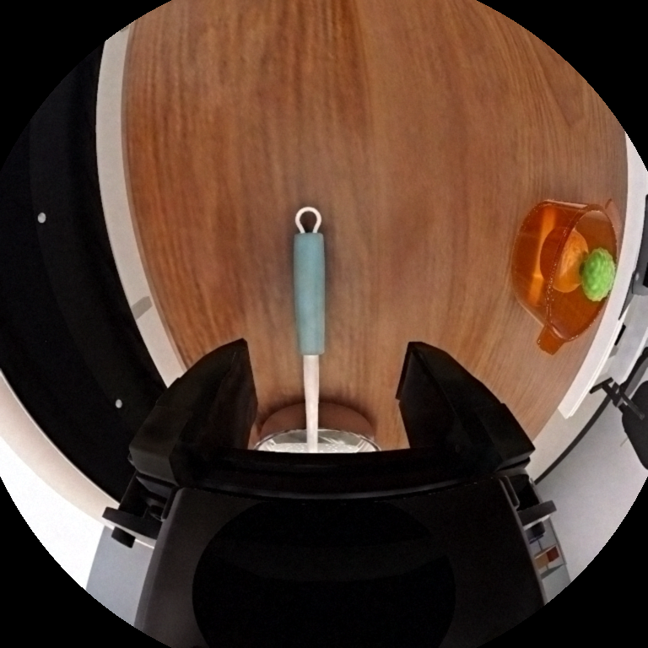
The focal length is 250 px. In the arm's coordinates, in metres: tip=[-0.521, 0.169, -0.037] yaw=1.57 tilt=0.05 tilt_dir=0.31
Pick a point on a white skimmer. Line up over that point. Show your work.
White skimmer: at (307, 264)
Spot straight below the gripper: (325, 307)
Gap right in the image ~ -0.008 m
Gap up in the image ~ 0.028 m
Image right, in the arm's axes = (cos(yaw), sin(yaw)) = (cos(1.57), sin(1.57)) = (0.001, 1.000)
Image up, in the arm's axes = (-sin(yaw), cos(yaw)) = (-1.000, 0.001)
Move = gap right * image right + gap up * image up = -0.008 * (0.001, 1.000) + 0.028 * (-1.000, 0.001) = (-0.028, -0.008) m
New position = tip + move = (-0.521, 0.169) + (-0.028, -0.008) = (-0.549, 0.161) m
Distance to move = sqrt((-0.028)**2 + (-0.008)**2) = 0.029 m
Lined up to begin with (within 0.02 m)? 0.029 >= 0.02, so no
